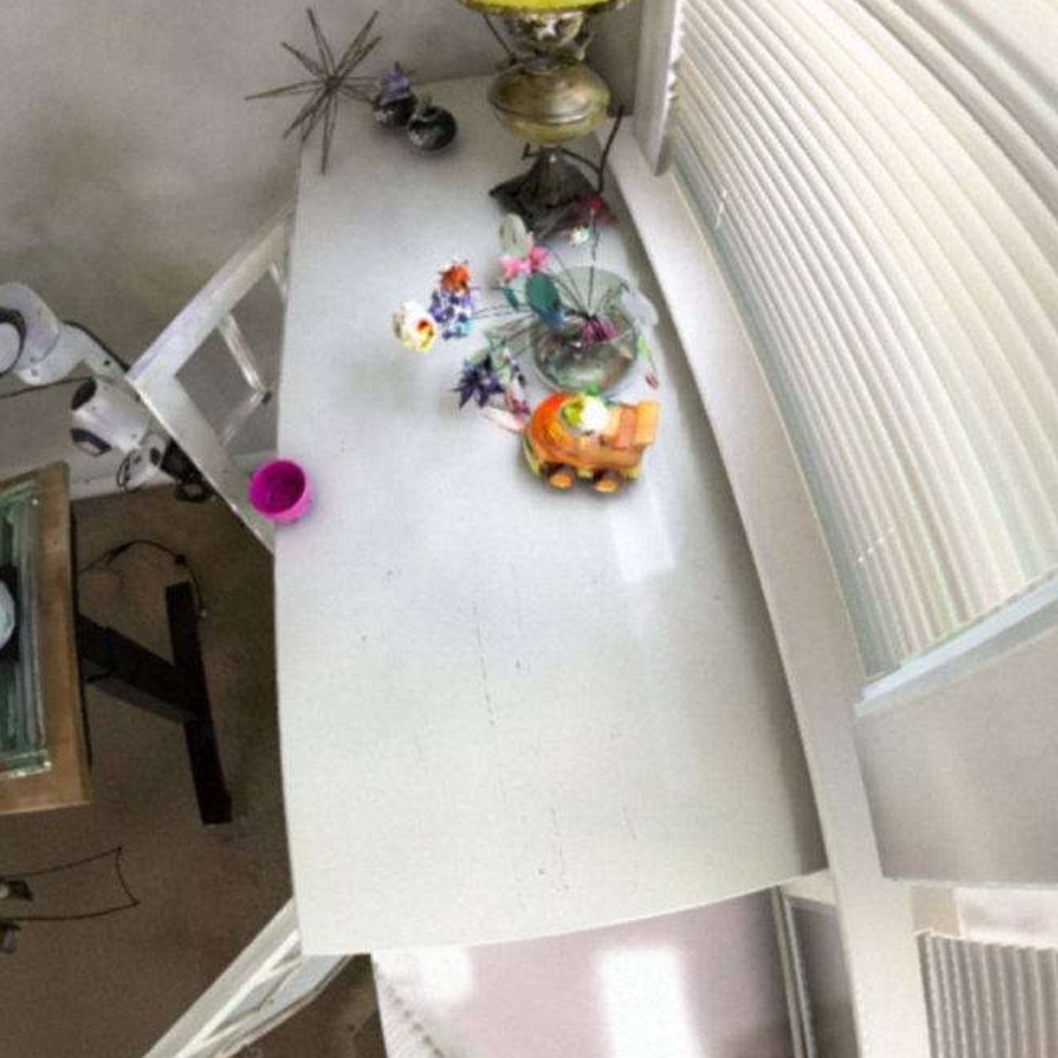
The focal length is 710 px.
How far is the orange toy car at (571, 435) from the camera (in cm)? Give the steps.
True size ≈ 11.2 cm
Edge pixels: (525, 429), (647, 445)
Size in pixels = √((647 − 525)² + (445 − 429)²) = 123 px
Distance = focal length × true size ÷ size in pixels = 710 × 11.2 ÷ 123 = 64.7 cm
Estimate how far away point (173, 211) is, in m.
1.143
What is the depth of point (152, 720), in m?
1.606
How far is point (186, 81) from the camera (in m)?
0.925
